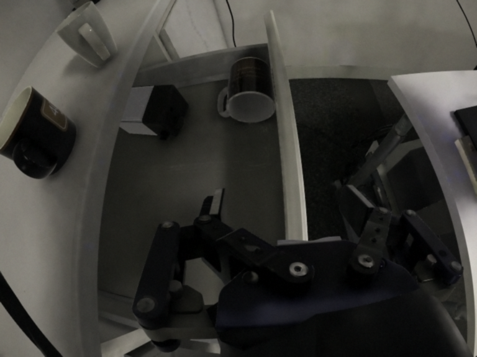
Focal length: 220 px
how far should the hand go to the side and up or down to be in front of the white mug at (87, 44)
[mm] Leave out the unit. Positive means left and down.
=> 255, -167
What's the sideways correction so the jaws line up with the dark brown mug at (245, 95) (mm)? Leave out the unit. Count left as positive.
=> 25
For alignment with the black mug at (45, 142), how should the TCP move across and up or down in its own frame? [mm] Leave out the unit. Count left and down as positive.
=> 258, -41
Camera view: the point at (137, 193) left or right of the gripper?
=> left
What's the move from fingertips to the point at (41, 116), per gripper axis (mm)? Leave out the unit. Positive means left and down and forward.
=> 257, -71, 34
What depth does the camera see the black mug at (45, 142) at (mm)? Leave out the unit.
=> 185
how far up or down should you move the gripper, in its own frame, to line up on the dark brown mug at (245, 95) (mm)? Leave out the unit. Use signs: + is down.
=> -65
